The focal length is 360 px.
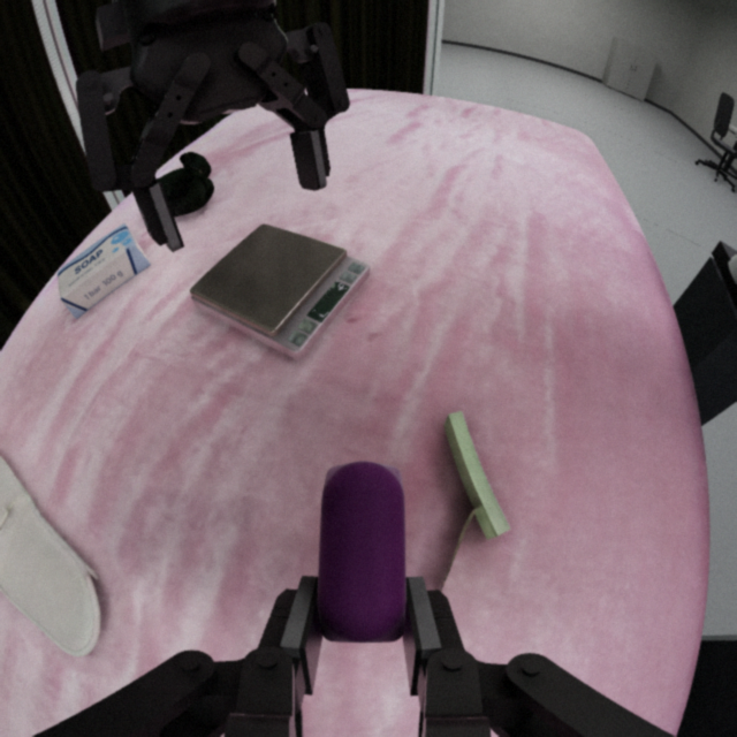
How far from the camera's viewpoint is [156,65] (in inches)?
4.00

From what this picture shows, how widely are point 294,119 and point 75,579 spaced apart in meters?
0.321

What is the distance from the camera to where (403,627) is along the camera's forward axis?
0.094 meters

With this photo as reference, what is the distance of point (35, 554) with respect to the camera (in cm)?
15.8

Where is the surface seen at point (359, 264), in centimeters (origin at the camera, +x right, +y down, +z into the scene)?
(-0.7, -8.5, 28.7)

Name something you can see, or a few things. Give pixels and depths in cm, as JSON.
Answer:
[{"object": "green strip", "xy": [479, 514], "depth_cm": 18.7}, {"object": "white slipper", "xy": [38, 548], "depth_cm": 16.1}, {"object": "kitchen scale", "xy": [260, 274], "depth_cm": 27.2}, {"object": "purple block", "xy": [378, 503], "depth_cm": 9.7}]

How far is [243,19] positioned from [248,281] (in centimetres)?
19.1

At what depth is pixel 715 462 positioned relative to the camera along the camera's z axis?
897mm

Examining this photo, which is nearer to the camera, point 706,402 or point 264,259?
point 264,259

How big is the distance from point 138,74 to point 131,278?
248 millimetres

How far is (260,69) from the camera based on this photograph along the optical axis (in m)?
0.129

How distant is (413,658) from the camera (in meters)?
0.072

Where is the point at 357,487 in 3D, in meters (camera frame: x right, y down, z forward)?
(-0.003, 0.034, 0.099)

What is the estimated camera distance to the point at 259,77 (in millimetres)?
133

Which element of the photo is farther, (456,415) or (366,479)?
(456,415)

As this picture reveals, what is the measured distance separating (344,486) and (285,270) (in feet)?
0.704

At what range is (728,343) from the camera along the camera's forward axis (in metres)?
0.310

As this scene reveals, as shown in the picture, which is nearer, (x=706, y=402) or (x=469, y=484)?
(x=469, y=484)
